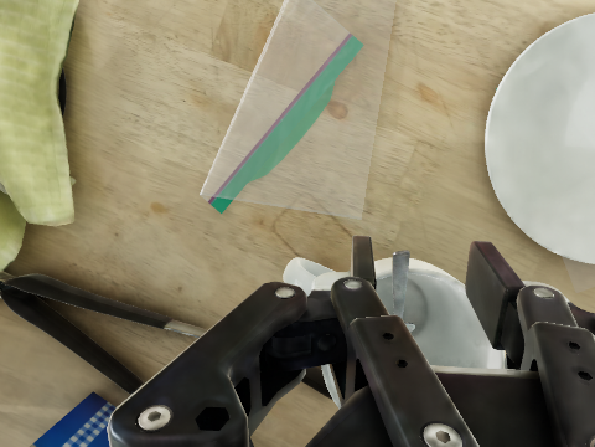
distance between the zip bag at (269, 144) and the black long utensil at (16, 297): 22 centimetres
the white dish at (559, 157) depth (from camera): 31 centimetres
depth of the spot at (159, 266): 36 centimetres
